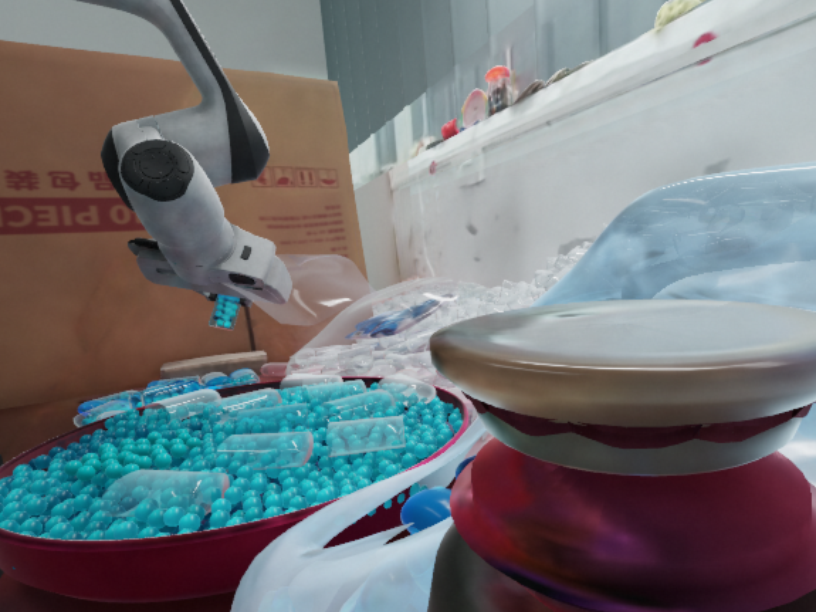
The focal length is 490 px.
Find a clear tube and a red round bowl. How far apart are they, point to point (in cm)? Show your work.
Clear tube: pixel (354, 430), depth ≈ 34.4 cm
Red round bowl: pixel (220, 553), depth ≈ 24.7 cm
Difference in the image plane ≈ 6.1 cm
Depth difference = 34.4 - 24.7 = 9.7 cm
Straight-line distance = √(difference in the image plane² + depth difference²) = √(6.1² + 9.7²) = 11.5 cm
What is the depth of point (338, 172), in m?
0.980
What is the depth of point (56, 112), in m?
0.751
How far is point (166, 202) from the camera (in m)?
0.521
